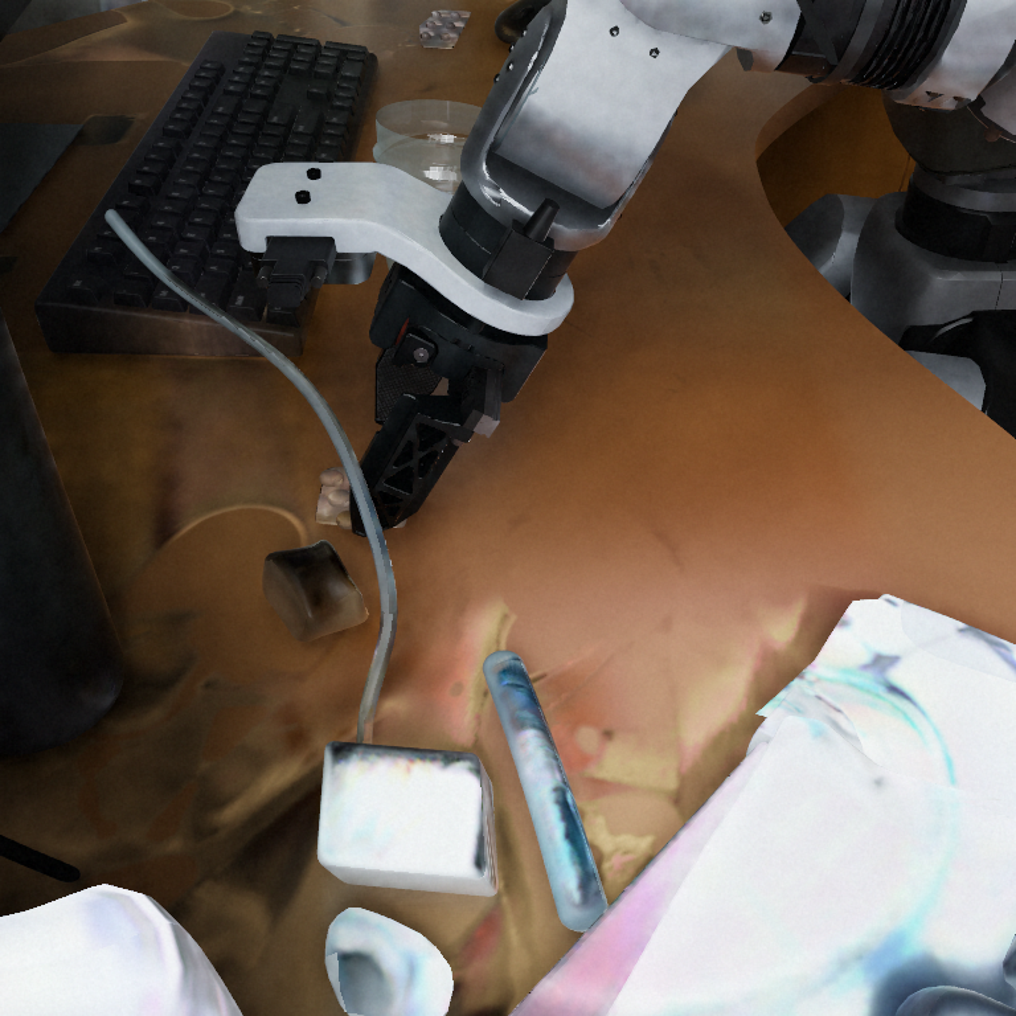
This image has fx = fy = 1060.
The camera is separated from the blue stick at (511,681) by 0.38 m.
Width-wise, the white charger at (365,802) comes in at 0.05 m.
